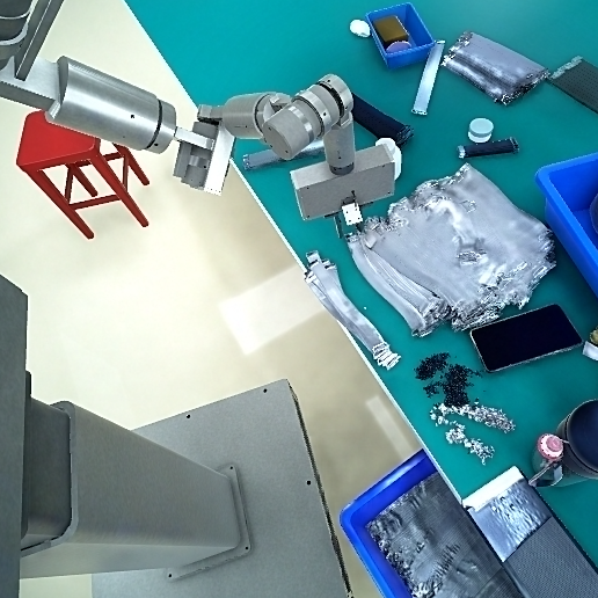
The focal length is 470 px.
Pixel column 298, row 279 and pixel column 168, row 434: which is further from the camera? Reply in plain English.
From the camera's viewpoint, the farther of pixel column 298, row 279 and pixel column 168, row 434 is pixel column 298, row 279.

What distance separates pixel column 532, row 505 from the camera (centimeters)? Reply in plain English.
The depth at pixel column 532, row 505 is 67 cm.

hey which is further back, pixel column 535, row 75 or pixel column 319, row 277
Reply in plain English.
Of pixel column 535, row 75 and pixel column 319, row 277, the one sitting further away is pixel column 535, row 75.

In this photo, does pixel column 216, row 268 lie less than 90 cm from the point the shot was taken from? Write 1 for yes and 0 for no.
0

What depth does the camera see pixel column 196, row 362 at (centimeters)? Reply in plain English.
Relative to the camera, pixel column 196, row 362 sits at a depth of 173 cm.

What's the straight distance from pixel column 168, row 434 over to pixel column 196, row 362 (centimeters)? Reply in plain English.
The distance separating pixel column 168, row 434 and pixel column 196, row 362 is roughly 55 cm.

